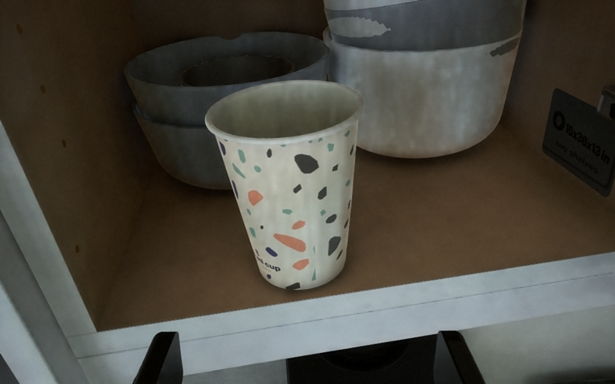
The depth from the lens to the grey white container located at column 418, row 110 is 37.7 cm.
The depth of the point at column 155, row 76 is 44.3 cm.
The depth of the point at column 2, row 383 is 28.5 cm.
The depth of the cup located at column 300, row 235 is 25.9 cm.
